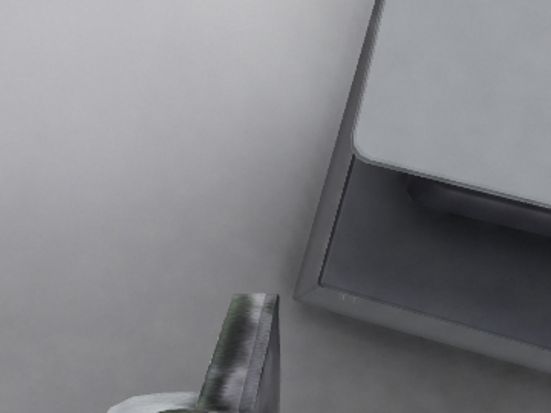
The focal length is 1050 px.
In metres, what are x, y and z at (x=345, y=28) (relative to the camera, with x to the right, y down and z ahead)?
(0.026, -0.067, 0.396)

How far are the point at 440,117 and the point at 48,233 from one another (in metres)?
0.181

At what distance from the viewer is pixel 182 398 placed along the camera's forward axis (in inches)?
5.20

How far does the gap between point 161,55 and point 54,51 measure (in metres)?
0.038

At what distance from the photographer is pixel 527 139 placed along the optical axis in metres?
0.249

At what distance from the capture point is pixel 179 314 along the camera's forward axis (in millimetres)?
378

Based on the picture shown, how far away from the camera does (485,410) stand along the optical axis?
0.380 meters

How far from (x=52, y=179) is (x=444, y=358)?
0.513 ft

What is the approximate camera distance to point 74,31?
390mm

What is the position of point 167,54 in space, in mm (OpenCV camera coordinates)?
(-40, -56, 391)

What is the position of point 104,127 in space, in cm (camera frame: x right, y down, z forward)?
(-6.2, -2.9, 38.6)

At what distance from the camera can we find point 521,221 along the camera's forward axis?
0.906 ft

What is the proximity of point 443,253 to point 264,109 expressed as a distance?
12.0cm

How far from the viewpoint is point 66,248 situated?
37.9cm

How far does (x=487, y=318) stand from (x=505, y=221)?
0.098 feet

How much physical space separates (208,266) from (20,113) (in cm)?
8.7

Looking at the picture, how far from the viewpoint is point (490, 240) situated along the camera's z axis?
29.5 cm

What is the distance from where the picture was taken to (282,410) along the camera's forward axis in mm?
376
